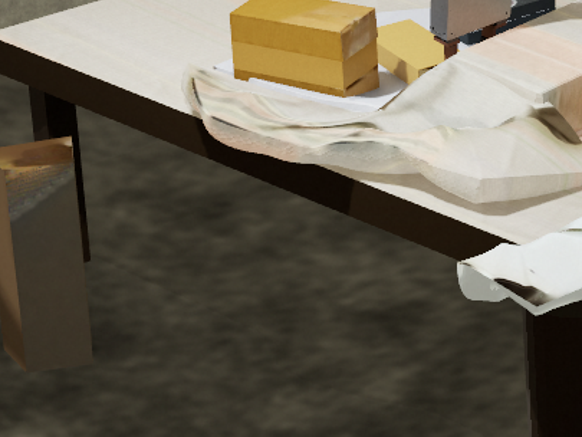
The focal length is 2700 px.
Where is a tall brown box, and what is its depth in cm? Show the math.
Location: (42, 229)
Edge pixels: (26, 143), (52, 369)
Apparent size = sqrt((52 - 26)^2 + (369 - 143)^2) = 227 px
Physical size: about 40.0 cm
Distance from the camera = focal length * physical size / apparent size = 2700 * 40.0 / 227 = 475.8 cm
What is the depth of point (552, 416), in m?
3.961
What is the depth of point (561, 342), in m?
3.899
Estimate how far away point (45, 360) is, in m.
4.633
